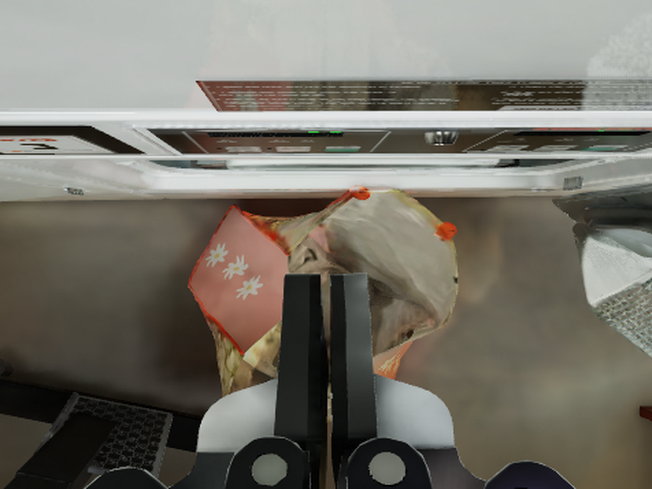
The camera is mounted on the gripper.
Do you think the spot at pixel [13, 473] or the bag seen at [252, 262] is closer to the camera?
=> the bag seen at [252, 262]
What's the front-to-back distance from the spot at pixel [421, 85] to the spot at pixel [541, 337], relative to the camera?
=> 1.21m
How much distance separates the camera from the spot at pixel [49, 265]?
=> 1.44m
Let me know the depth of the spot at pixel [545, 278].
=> 1.47m
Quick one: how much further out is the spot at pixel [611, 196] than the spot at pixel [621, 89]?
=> 0.55m
